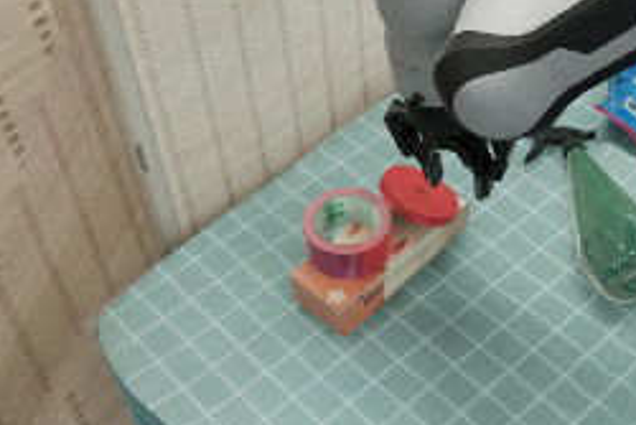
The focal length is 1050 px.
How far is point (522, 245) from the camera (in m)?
1.27
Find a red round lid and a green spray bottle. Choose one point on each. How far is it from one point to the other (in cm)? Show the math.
Red round lid: at (413, 197), depth ≈ 120.2 cm
Green spray bottle: at (606, 217), depth ≈ 117.2 cm
Gap across the image ≈ 21.7 cm
Depth gap = 120.2 - 117.2 = 3.0 cm
Total distance = sqrt(gap across the image^2 + depth gap^2) = sqrt(21.7^2 + 3.0^2) = 21.9 cm
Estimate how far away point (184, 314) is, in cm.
123.1
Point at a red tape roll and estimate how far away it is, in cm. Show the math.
Position in the image: (347, 255)
Edge pixels: (348, 188), (348, 279)
Apparent span = 279 - 188 = 91 px
Physical span ≈ 10.9 cm
Depth = focal length * physical span / apparent span = 1050 * 10.9 / 91 = 125.8 cm
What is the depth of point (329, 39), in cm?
133.3
